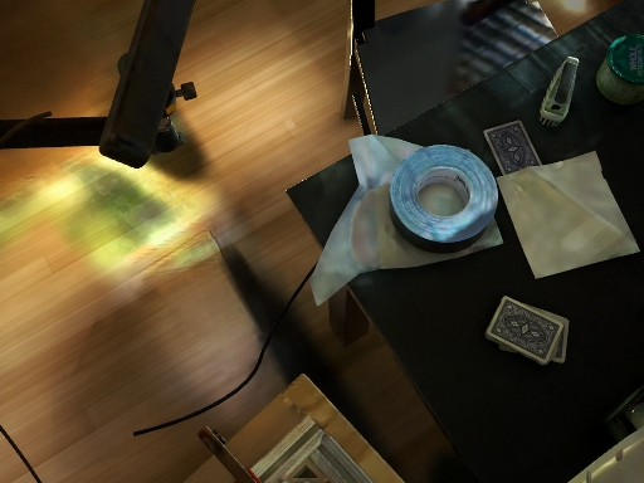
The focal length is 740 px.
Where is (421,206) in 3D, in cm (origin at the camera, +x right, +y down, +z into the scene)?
(14.2, -4.9, 105.2)

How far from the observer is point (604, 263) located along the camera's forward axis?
1.069 m

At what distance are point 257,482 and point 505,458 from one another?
333mm

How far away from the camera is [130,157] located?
541mm

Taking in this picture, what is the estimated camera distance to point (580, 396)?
1.000 metres

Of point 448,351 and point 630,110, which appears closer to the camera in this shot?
point 448,351

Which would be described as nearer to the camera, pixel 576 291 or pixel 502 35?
pixel 576 291

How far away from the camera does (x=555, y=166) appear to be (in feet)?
3.681

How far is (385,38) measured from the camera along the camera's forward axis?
156.5 centimetres

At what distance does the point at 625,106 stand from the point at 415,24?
55.6 cm

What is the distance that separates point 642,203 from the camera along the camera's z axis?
1.102m

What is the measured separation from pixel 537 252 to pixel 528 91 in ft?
0.902

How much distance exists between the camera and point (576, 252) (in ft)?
3.520

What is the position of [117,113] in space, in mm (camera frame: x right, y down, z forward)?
(-148, -92, 536)

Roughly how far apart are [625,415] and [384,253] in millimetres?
383

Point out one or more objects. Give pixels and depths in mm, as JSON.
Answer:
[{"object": "paper", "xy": [572, 193], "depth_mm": 1104}, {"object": "green tub", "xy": [614, 93], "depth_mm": 1149}, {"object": "tape roll", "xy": [403, 188], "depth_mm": 1063}, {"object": "card", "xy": [512, 157], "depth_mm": 1131}]

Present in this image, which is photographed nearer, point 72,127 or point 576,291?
point 72,127

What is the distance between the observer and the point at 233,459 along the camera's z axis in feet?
2.820
